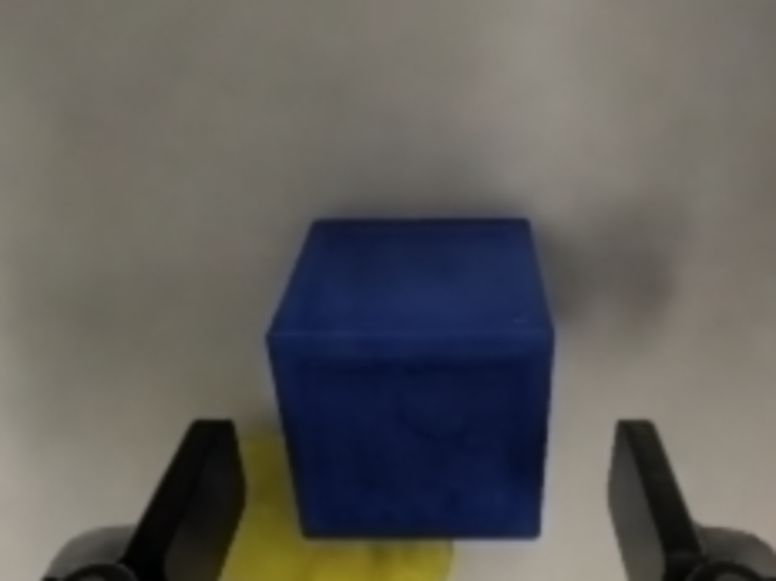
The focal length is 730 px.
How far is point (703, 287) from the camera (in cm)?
18.7
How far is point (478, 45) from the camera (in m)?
0.155
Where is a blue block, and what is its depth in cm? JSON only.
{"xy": [404, 371], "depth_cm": 13.6}
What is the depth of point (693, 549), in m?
0.108
